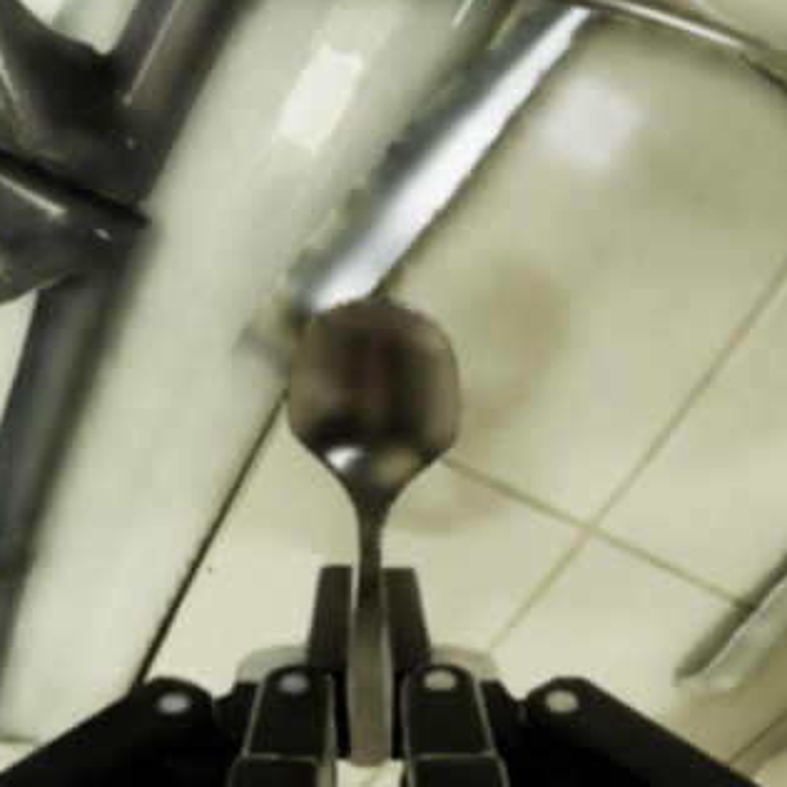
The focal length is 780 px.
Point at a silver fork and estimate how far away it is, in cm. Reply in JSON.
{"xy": [369, 230], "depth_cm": 14.3}
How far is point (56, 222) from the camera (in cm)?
15.1
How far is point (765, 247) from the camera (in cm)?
14.8
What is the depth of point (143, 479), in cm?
19.7
